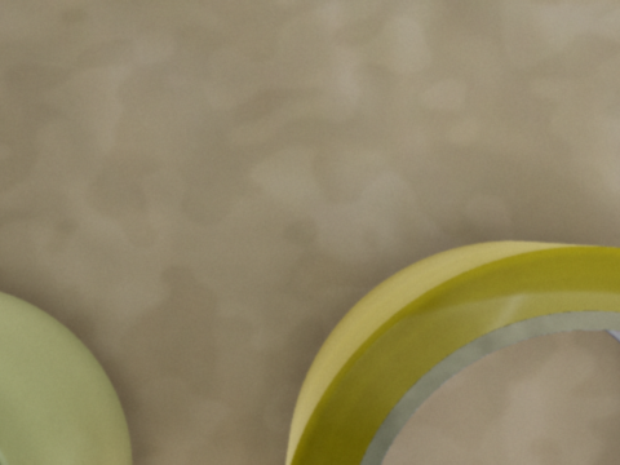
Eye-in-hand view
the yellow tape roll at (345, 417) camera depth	10.7 cm
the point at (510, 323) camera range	10.7 cm
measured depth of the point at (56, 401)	12.6 cm
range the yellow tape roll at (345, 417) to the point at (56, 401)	5.6 cm
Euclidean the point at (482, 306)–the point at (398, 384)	1.9 cm
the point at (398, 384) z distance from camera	10.7 cm
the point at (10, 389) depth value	11.5 cm
